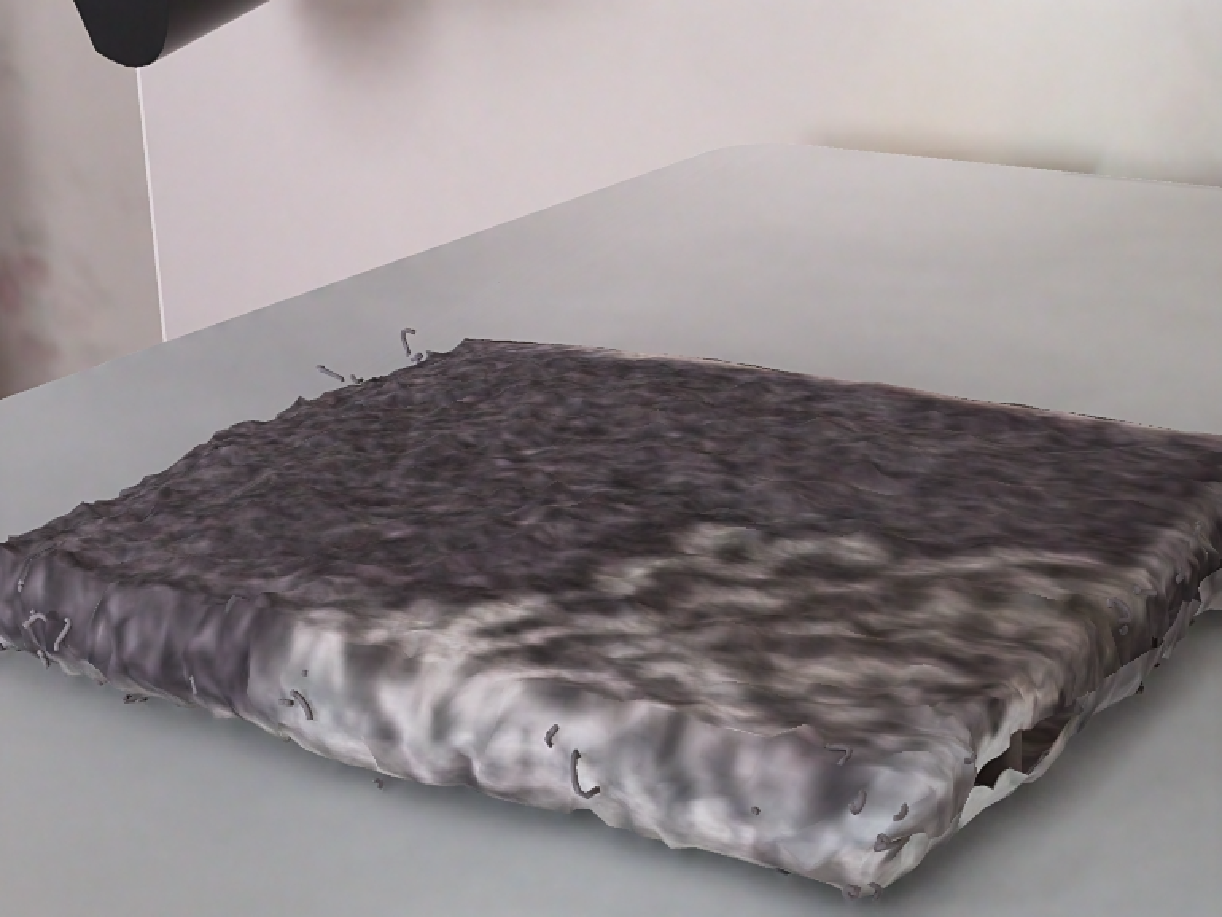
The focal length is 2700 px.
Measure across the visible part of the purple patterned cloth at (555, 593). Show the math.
Actual span ≈ 20.1 cm
Endpoints: (60, 517), (1142, 684)
Span in the image = √((1142 - 60)² + (684 - 517)²) = 1095 px
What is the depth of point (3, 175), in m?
1.217
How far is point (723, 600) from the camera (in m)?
0.445
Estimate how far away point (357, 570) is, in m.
0.461
